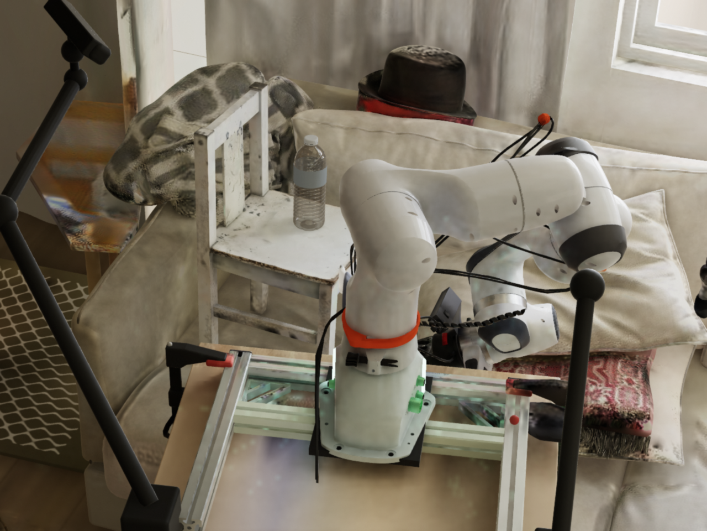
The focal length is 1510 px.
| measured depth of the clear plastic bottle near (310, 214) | 3.0 meters. |
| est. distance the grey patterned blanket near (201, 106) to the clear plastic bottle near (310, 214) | 0.4 meters. |
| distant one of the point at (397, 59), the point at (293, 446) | The point at (397, 59). |
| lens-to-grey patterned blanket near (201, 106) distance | 3.3 meters. |
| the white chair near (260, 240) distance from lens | 3.0 meters. |
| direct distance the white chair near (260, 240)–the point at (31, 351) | 1.0 meters. |
